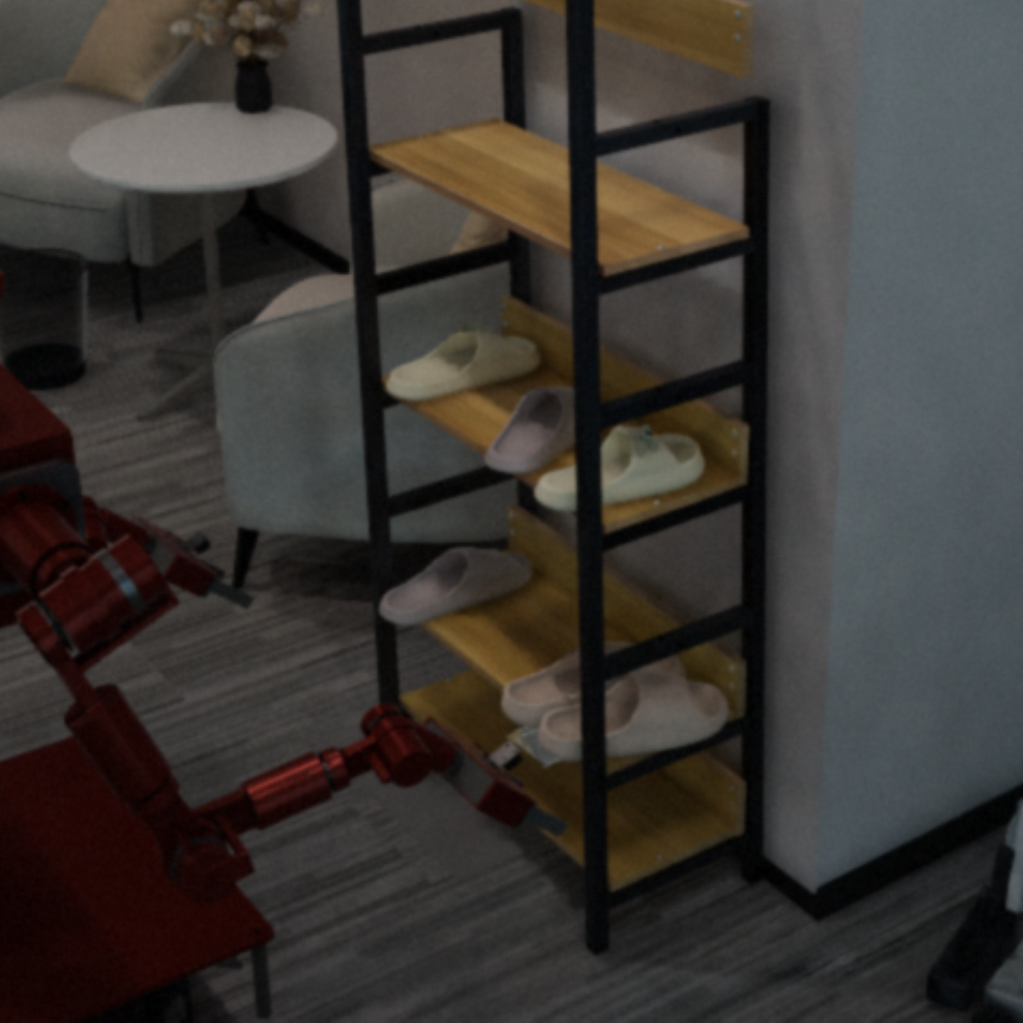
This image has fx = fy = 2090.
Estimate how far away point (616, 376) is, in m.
3.071
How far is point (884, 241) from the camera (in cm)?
268.8
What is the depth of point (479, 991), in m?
2.936
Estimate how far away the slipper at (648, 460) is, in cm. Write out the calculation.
Real size: about 9.3 cm
Edge pixels: (641, 426), (656, 494)
Size in pixels = sqrt((656 - 641)^2 + (494 - 426)^2) = 70 px
Depth = focal length * real size / size in pixels = 2090 * 9.3 / 70 = 277.7 cm
